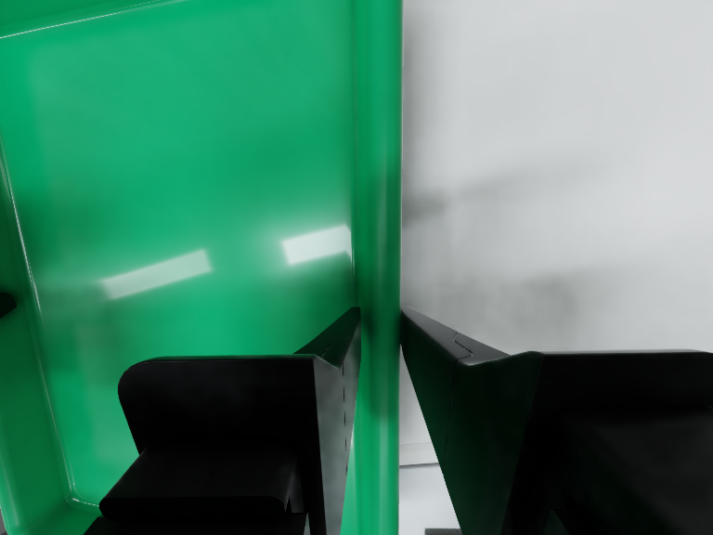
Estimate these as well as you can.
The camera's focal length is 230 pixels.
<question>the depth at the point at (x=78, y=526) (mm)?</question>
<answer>Roughly 160 mm from the viewpoint.</answer>
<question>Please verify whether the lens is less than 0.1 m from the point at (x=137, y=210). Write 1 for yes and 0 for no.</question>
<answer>0</answer>
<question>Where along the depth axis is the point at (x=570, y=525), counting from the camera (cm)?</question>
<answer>About 3.1 cm from the camera.</answer>
